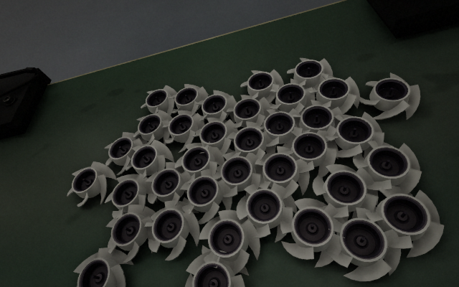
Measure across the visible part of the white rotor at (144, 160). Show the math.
Physical span ≈ 4.1 cm
Edge pixels: (125, 169), (169, 149)
Span in the image = sqrt((169 - 125)^2 + (169 - 149)^2) = 48 px
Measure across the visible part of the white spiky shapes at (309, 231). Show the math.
Physical span ≈ 4.0 cm
Edge pixels: (307, 198), (312, 258)
Span in the image = sqrt((312 - 307)^2 + (258 - 198)^2) = 60 px
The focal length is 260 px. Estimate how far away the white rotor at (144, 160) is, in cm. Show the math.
Depth = focal length * physical span / span in the image = 260 * 4.1 / 48 = 22.2 cm
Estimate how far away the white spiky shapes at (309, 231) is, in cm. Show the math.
Depth = focal length * physical span / span in the image = 260 * 4.0 / 60 = 17.3 cm
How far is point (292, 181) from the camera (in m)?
0.184
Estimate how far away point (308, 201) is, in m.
0.180
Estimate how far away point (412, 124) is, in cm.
20.2
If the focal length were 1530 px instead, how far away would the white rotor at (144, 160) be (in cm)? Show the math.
Depth = focal length * physical span / span in the image = 1530 * 4.1 / 48 = 130.7 cm
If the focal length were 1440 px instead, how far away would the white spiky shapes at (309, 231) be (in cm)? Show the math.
Depth = focal length * physical span / span in the image = 1440 * 4.0 / 60 = 96.0 cm
